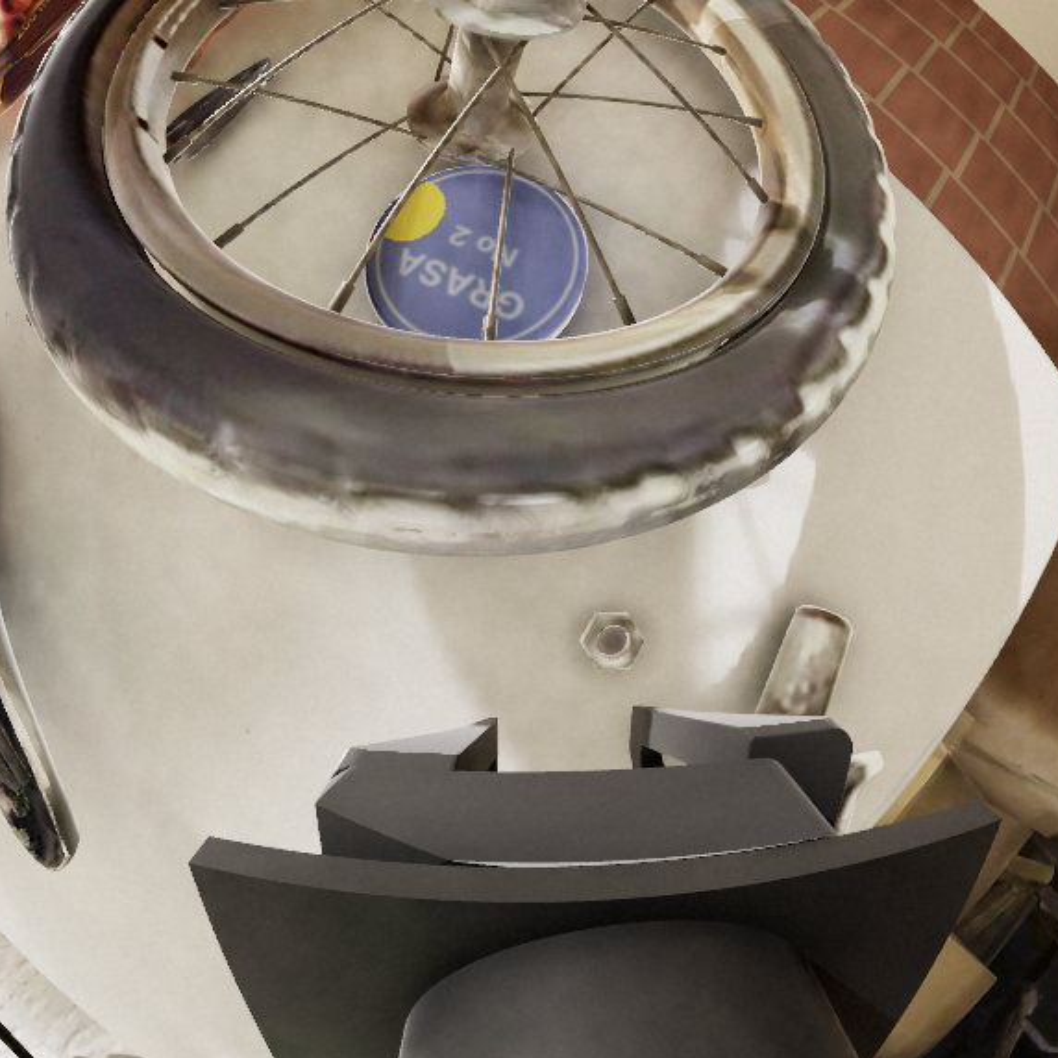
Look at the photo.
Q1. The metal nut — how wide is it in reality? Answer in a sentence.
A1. The span of the metal nut from edge to edge is 2.1 centimeters.

